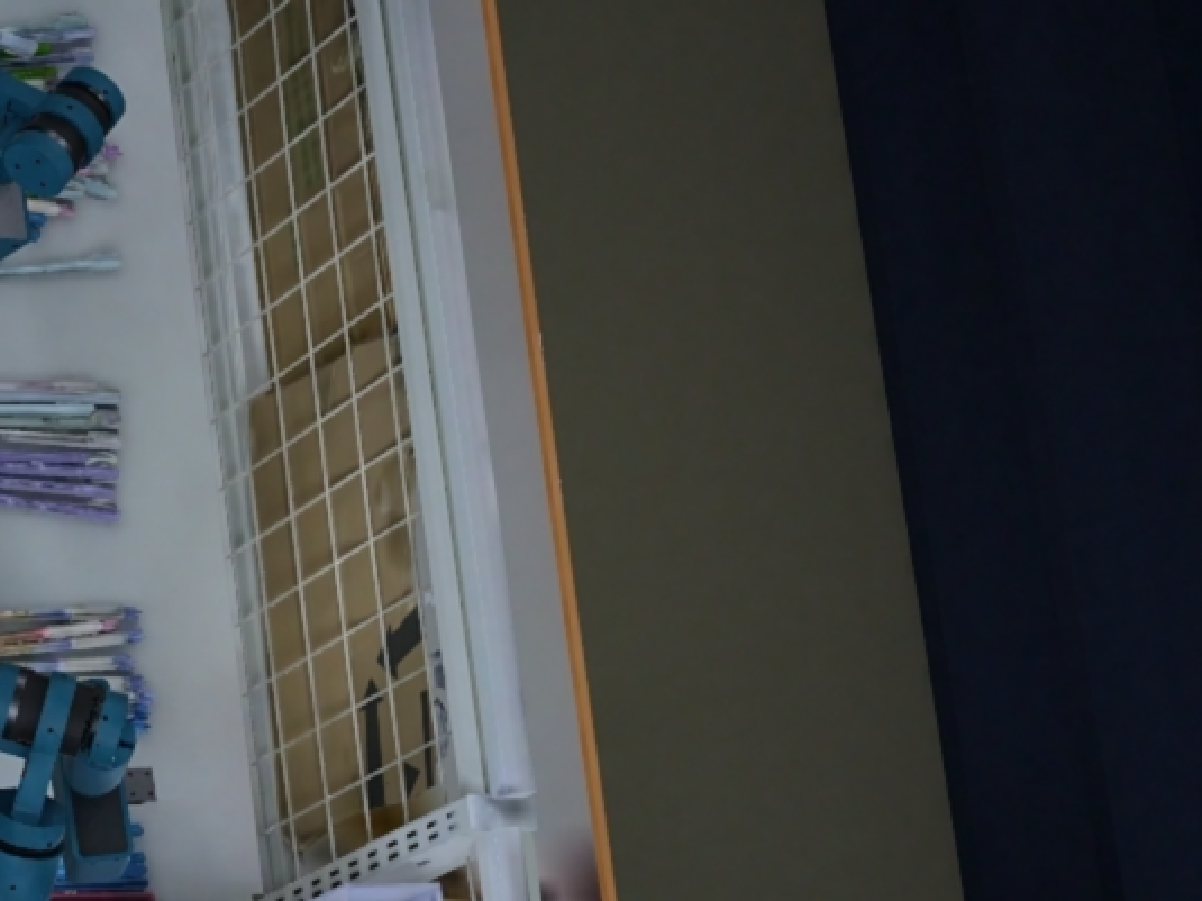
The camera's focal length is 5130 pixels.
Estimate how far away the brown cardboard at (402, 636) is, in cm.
425.1
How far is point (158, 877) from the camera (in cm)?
428.3
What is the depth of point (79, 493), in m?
4.34
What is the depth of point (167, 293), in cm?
445.2
